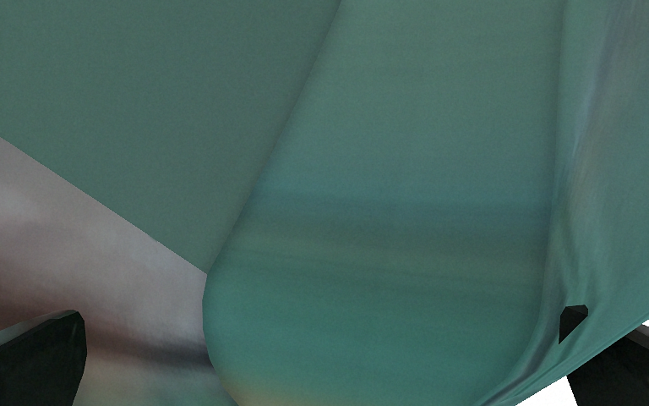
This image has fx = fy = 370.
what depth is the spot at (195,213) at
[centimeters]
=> About 13.8 centimeters from the camera.
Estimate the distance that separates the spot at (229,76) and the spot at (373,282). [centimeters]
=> My estimate is 9.4 centimeters.
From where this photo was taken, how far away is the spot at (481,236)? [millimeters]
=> Around 131 millimeters.
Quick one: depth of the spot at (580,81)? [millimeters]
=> I'd say 113 millimeters.
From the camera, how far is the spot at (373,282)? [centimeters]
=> Its depth is about 13.7 centimeters.
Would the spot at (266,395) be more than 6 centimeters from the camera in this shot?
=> Yes.
